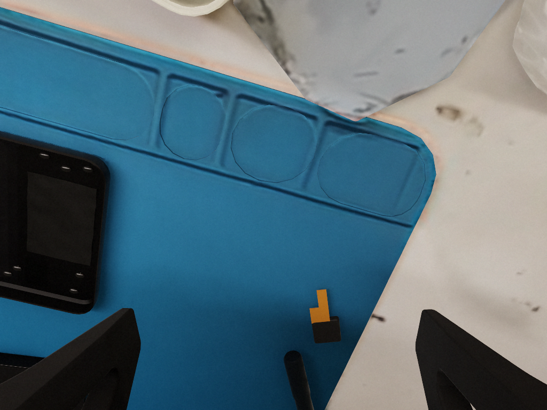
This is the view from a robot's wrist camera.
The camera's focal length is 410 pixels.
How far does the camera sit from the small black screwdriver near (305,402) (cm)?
18.9 centimeters

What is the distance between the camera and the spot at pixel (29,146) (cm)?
14.1 centimeters

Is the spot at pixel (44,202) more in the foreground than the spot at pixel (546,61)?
No

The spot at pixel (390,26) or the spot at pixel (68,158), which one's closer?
The spot at pixel (390,26)

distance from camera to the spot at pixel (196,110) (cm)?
14.3 centimeters

